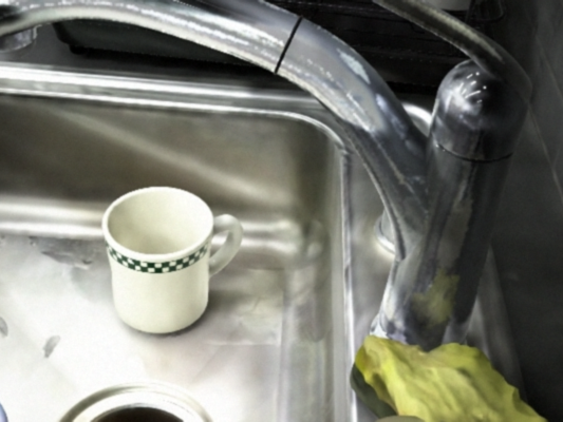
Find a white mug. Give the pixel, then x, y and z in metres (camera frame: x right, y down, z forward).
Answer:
(146,227), at (-0.107, 0.013, 0.664)

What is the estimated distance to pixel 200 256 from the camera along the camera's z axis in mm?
611

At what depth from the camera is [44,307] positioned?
663 mm

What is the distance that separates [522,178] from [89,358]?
35.2cm

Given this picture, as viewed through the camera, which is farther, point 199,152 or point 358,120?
point 199,152

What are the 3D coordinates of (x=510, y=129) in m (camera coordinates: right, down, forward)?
(0.102, -0.037, 0.375)

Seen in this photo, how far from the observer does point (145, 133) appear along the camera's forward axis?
68.8cm

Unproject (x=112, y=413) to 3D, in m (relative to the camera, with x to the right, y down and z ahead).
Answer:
(-0.122, 0.146, 0.605)

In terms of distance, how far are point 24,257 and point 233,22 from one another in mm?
393

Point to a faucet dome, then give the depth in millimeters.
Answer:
(474,97), 369 millimeters

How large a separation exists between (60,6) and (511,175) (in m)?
0.371

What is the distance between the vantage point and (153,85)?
68.5 centimetres

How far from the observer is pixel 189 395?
0.614m

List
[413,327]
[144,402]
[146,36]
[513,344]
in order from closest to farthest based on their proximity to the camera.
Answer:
[413,327], [513,344], [144,402], [146,36]

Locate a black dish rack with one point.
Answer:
(319,4)

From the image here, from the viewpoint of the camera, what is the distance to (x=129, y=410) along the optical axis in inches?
24.02

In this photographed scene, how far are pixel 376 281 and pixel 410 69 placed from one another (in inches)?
8.78

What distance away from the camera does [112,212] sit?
0.626m

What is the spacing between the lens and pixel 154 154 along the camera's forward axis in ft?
2.304

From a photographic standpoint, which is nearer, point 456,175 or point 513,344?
point 456,175

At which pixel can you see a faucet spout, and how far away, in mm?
[198,22], 383 mm
